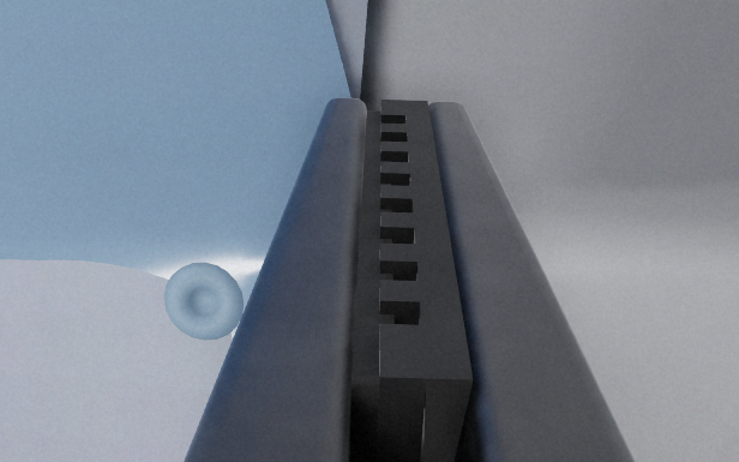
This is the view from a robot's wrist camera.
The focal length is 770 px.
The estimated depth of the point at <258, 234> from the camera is 10.0 cm.
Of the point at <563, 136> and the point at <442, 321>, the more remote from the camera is the point at <563, 136>.
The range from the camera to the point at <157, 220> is 10.2 cm.
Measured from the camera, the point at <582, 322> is 10.5 cm away.
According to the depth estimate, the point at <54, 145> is 10.1 cm from the camera.
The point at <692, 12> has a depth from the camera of 9.6 cm.
